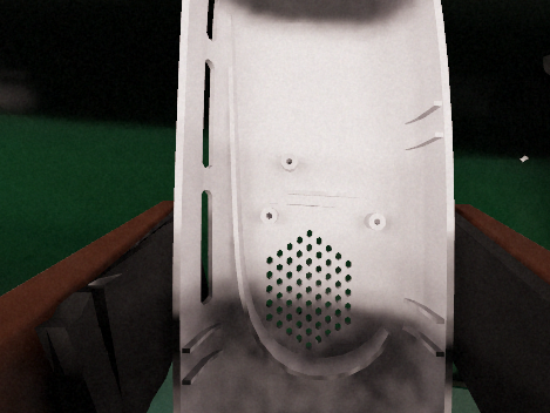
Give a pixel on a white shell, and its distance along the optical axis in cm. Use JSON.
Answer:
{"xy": [326, 58], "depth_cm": 7.3}

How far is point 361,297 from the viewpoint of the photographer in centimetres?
7.0

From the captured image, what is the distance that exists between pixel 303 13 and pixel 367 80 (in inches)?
1.00

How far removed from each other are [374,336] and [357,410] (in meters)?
0.019

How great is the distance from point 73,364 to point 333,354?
0.055 meters

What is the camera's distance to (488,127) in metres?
0.197

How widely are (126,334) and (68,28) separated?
0.350 meters

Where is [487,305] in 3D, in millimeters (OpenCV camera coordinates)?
(33, 15, 41)

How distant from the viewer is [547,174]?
0.180 m

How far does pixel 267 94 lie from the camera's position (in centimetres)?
7.3

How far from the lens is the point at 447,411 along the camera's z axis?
52 millimetres

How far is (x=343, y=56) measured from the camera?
0.236ft

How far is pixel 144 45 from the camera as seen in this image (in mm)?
270

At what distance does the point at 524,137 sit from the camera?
190 mm

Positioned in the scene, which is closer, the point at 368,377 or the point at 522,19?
the point at 368,377

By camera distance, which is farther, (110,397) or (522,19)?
(522,19)

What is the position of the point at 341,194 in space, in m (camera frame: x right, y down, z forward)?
(0.017, -0.003, 0.069)

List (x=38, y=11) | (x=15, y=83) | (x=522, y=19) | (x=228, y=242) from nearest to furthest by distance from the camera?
(x=228, y=242) < (x=522, y=19) < (x=15, y=83) < (x=38, y=11)
